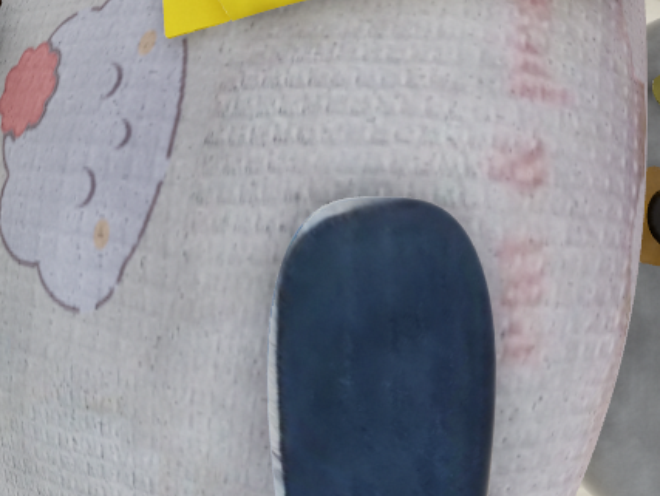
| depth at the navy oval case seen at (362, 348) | 110 mm. |
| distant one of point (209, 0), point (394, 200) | Point (209, 0). |
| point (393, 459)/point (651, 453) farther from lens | Point (651, 453). |
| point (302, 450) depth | 113 mm. |
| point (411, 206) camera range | 116 mm. |
